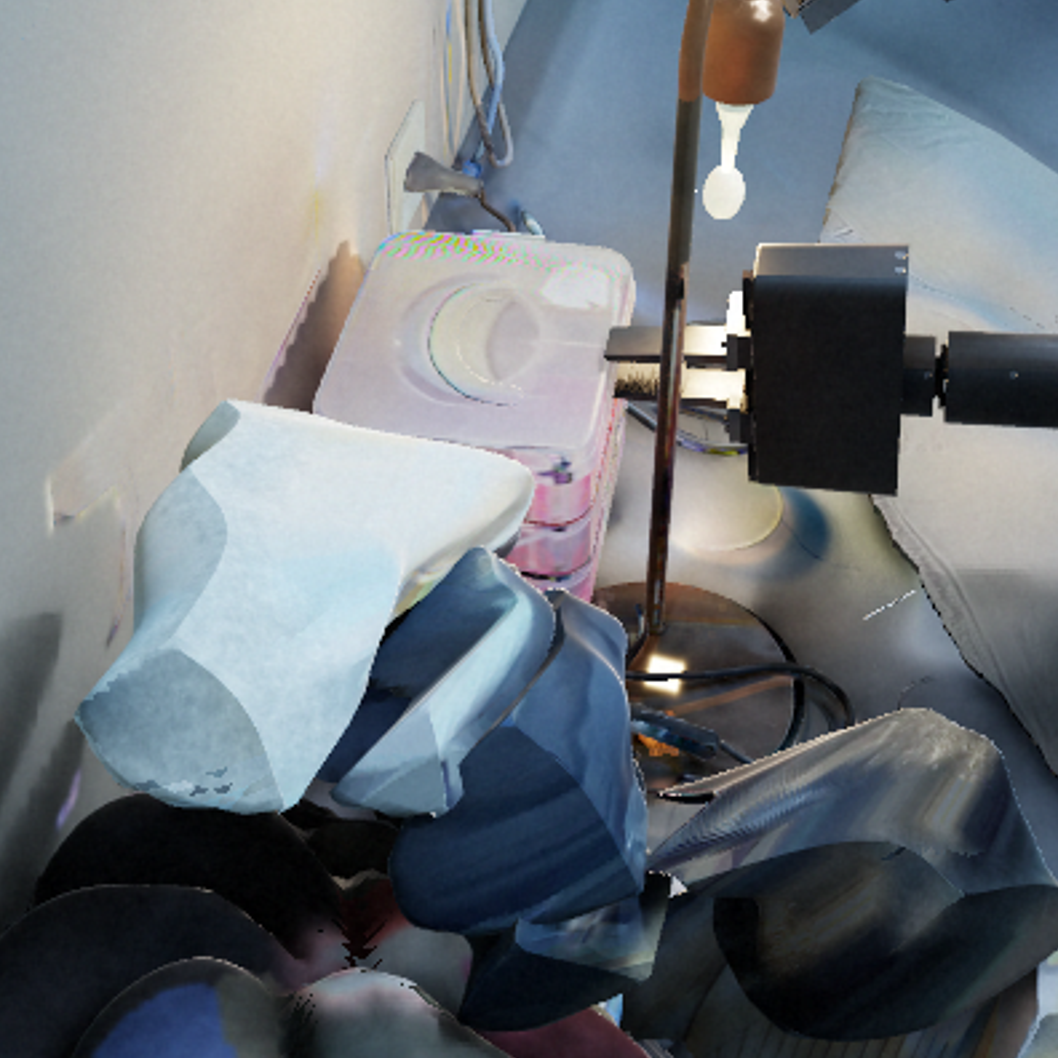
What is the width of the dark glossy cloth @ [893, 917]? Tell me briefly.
12.7 cm, roughly.
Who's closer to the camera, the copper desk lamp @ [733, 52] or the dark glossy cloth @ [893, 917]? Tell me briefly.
The nearer one is the dark glossy cloth.
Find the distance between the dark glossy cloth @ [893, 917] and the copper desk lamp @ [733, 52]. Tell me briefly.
Close to 40.9 cm.
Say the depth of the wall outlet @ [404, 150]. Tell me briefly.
Around 111.5 cm.
